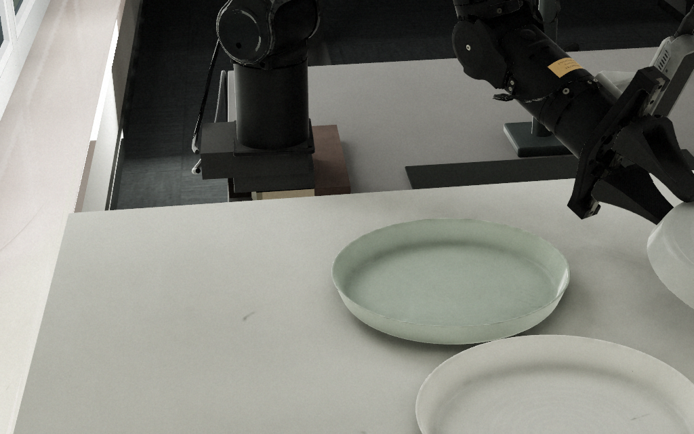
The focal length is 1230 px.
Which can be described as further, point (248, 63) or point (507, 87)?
point (248, 63)

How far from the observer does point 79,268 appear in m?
1.02

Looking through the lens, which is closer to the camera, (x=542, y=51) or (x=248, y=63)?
(x=542, y=51)

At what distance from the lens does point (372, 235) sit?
101.9cm

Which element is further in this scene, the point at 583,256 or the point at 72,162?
the point at 72,162

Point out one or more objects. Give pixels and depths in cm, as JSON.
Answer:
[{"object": "green round dish", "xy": [412, 289], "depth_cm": 96.6}]

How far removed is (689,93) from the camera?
149.3cm

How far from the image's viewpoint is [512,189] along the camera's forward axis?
114.7cm

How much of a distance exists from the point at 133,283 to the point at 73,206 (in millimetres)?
1097

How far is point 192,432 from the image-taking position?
805 millimetres

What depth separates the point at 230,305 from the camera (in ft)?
3.15

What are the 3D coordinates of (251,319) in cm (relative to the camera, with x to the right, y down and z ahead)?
(-7.3, 7.8, 93.9)

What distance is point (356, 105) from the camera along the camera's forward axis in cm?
149.1

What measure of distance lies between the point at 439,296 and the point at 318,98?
61.0cm

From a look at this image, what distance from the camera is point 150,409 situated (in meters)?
0.83

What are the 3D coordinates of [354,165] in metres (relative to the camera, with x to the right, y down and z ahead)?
(0.008, -0.055, 1.317)

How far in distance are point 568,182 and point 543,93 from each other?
176 mm
